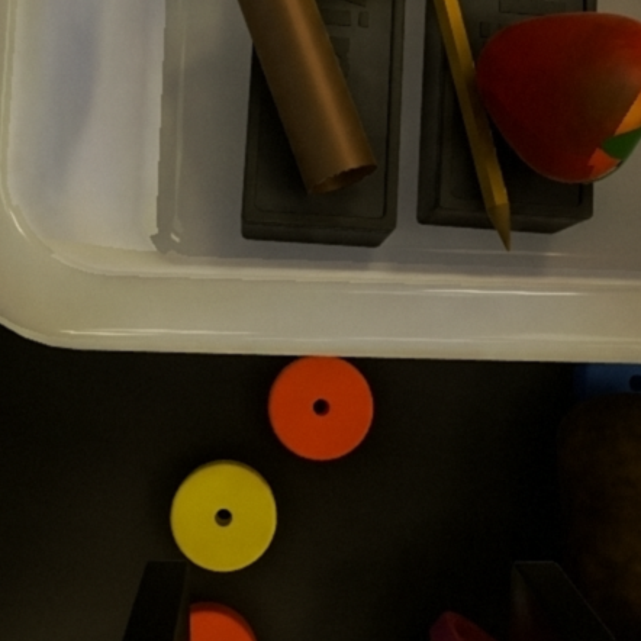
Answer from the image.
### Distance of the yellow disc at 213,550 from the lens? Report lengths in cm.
Approx. 24.8cm

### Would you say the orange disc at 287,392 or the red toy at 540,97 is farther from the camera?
The orange disc

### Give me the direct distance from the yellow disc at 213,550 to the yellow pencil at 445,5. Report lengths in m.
Approx. 0.183m

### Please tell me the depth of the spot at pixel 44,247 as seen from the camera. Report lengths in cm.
Approx. 16.1cm

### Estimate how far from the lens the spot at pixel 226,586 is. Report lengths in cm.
Approx. 25.8cm

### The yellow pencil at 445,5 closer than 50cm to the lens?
Yes

